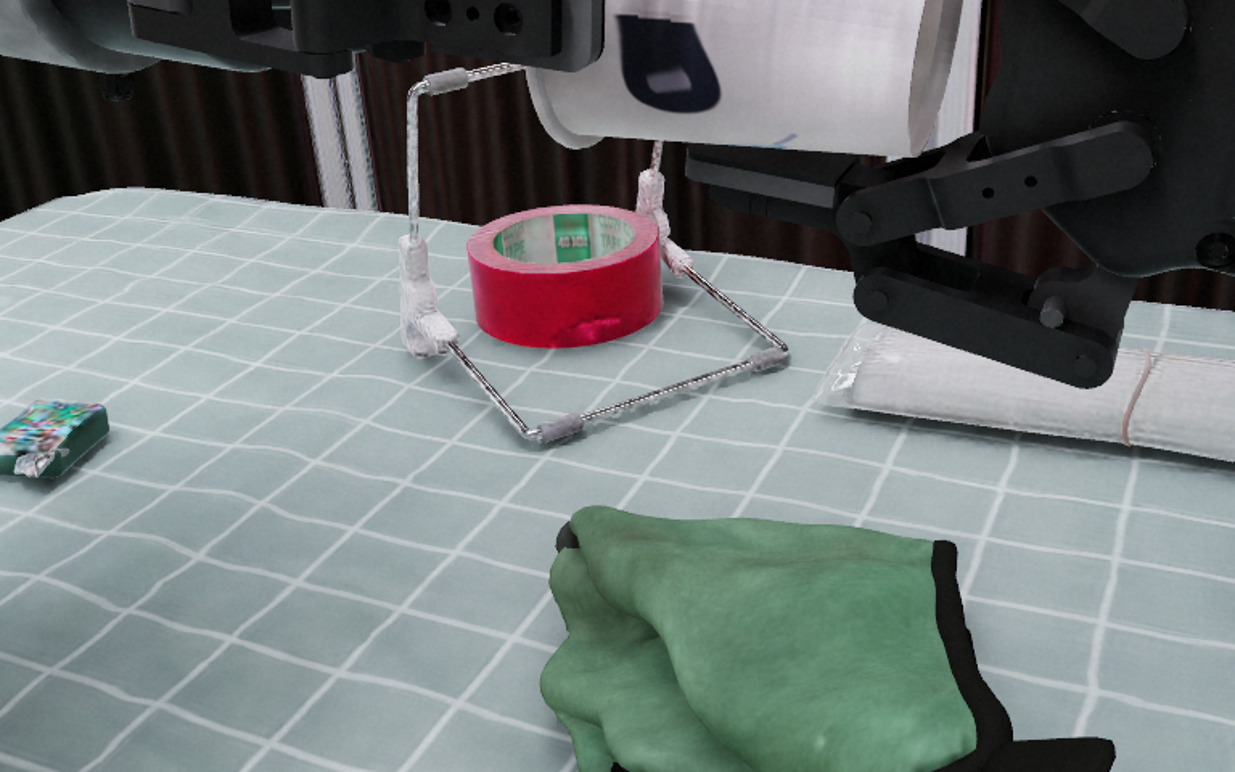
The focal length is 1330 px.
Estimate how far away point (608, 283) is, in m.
0.678
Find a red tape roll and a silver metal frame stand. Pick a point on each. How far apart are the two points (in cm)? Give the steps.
Red tape roll: pixel (533, 287), depth ≈ 67.4 cm
Silver metal frame stand: pixel (441, 336), depth ≈ 65.1 cm
Difference in the image plane ≈ 5.1 cm
Depth difference = 67.4 − 65.1 = 2.3 cm
Total distance = √(difference in the image plane² + depth difference²) = √(5.1² + 2.3²) = 5.6 cm
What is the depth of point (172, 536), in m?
0.547
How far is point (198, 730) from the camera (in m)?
0.442
